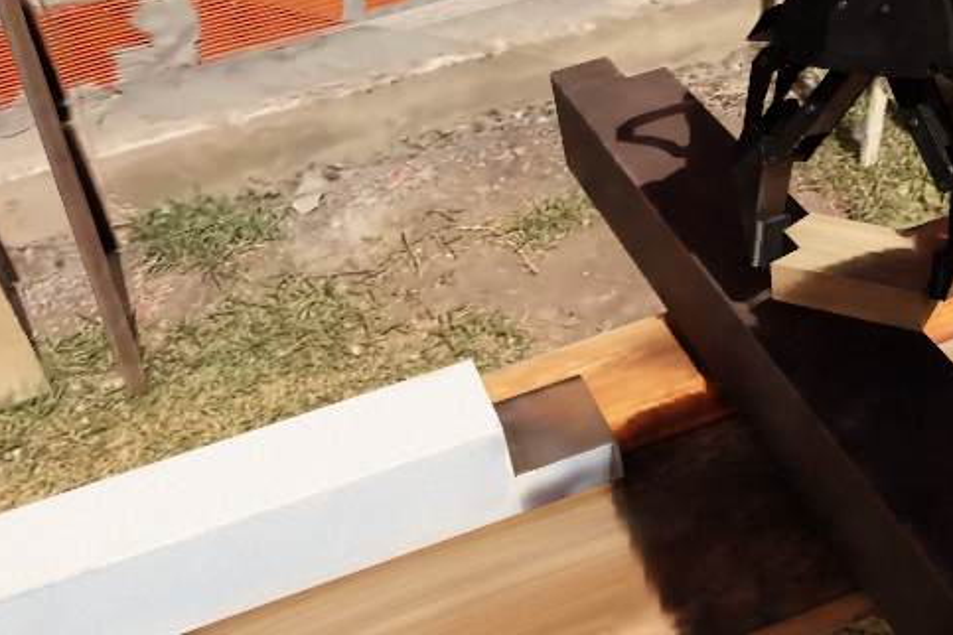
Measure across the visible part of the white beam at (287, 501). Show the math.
Real span ≈ 7.4 cm
Edge pixels: (263, 428), (315, 587)
Span in the image = √((315 − 263)² + (587 − 428)²) = 167 px
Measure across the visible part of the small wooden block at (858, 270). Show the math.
Real span ≈ 6.1 cm
Edge pixels: (783, 255), (929, 284)
Span in the image = √((929 − 783)² + (284 − 255)²) = 149 px
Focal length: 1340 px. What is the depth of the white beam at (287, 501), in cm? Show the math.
Distance = focal length × real span ÷ span in the image = 1340 × 7.4 ÷ 167 = 59.4 cm
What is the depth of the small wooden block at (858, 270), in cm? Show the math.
Distance = focal length × real span ÷ span in the image = 1340 × 6.1 ÷ 149 = 54.9 cm
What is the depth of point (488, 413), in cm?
59.0
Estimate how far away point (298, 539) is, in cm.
57.4
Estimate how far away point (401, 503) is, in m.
0.583
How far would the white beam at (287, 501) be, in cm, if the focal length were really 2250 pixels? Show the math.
Distance = focal length × real span ÷ span in the image = 2250 × 7.4 ÷ 167 = 99.7 cm
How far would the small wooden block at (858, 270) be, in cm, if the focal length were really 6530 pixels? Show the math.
Distance = focal length × real span ÷ span in the image = 6530 × 6.1 ÷ 149 = 267.3 cm
